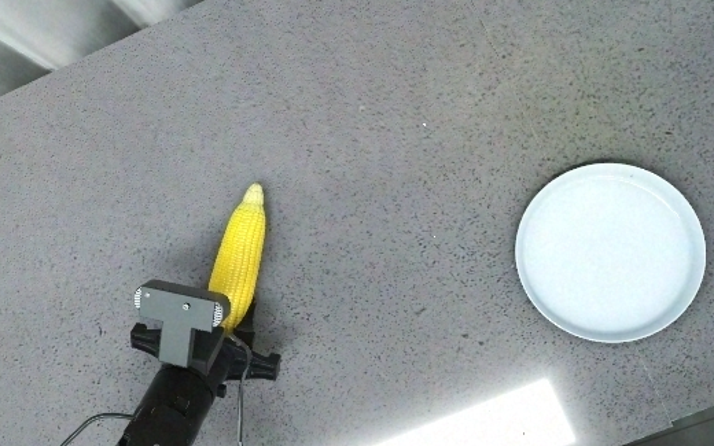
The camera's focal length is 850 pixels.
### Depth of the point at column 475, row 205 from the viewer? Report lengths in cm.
85.7 centimetres

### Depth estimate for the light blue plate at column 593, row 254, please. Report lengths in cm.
84.3 centimetres

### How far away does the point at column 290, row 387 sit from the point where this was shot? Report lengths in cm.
85.2 centimetres

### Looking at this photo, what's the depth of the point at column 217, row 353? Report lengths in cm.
75.4 centimetres

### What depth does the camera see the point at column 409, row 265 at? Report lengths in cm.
85.5 centimetres

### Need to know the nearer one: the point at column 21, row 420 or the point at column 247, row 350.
The point at column 247, row 350

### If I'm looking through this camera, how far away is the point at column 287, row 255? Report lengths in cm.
86.3 centimetres

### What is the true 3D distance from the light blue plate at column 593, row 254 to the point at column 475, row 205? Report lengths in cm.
11.9 centimetres

